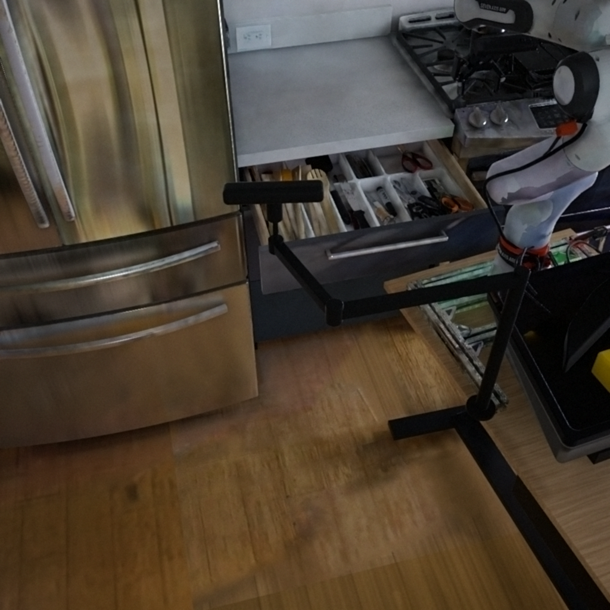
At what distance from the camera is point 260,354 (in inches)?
102.94

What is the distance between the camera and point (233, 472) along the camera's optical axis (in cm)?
226.6

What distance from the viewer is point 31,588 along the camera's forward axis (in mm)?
2003

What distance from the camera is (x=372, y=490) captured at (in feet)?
7.27

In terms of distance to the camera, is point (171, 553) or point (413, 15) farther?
point (413, 15)

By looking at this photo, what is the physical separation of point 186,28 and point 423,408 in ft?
5.01

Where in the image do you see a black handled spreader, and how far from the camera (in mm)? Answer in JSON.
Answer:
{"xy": [356, 208], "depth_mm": 1992}

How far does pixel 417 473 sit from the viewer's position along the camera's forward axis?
7.412 ft

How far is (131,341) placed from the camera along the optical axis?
194.2 cm

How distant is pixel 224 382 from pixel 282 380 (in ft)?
0.99

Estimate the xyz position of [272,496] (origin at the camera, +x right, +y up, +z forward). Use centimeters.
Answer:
(-10.4, -61.4, 220.4)

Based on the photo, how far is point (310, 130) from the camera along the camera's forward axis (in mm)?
2045

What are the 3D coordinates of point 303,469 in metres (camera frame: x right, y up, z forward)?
(-0.005, -0.544, 2.271)

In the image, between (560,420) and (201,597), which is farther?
(201,597)

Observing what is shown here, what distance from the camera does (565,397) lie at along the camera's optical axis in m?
1.33

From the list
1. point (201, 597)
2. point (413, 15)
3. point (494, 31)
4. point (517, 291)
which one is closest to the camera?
point (517, 291)

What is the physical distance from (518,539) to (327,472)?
0.62 metres

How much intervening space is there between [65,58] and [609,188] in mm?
1808
